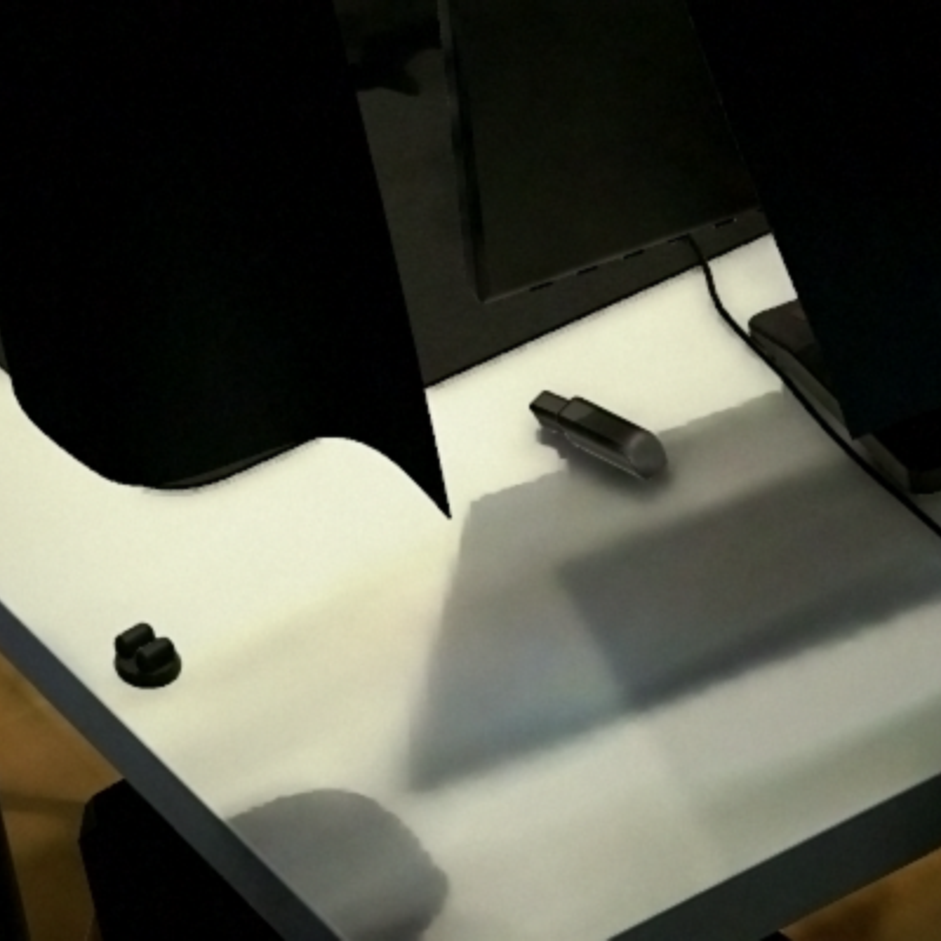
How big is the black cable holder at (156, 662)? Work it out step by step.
Actual size ≈ 2.7 cm
Opposite edges: (115, 656), (178, 656)
Apparent size = 178 − 115 = 63 px
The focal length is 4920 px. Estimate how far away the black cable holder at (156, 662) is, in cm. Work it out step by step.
Depth = focal length × actual size ÷ apparent size = 4920 × 2.7 ÷ 63 = 210.9 cm
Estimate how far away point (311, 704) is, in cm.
195.8
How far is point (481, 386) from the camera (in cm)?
213.7
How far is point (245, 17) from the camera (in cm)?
179.0
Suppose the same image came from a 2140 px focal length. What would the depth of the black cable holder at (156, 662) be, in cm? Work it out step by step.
Depth = focal length × actual size ÷ apparent size = 2140 × 2.7 ÷ 63 = 91.7 cm
